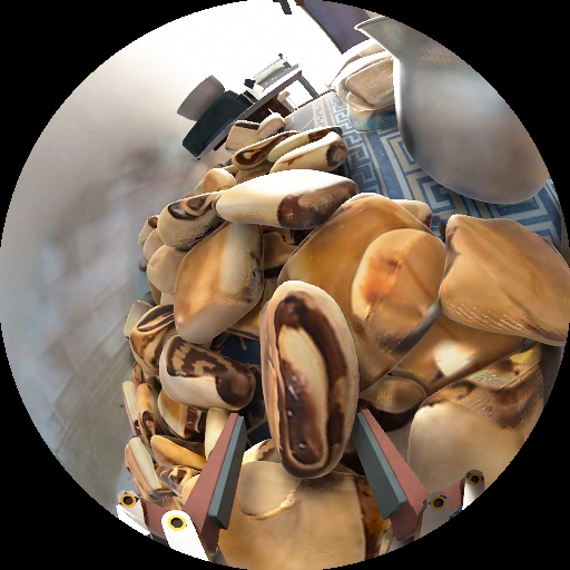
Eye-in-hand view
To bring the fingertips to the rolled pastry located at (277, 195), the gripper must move 1.3 cm left, 13.8 cm up and 4.5 cm forward.
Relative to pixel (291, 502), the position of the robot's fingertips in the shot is higher.
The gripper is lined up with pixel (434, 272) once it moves 7.9 cm right and 8.5 cm up.
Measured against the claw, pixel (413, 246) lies right.
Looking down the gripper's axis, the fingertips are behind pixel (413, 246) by 1.5 cm.
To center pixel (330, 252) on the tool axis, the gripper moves 2.1 cm right and 9.7 cm up.
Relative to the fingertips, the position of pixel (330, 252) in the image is higher.
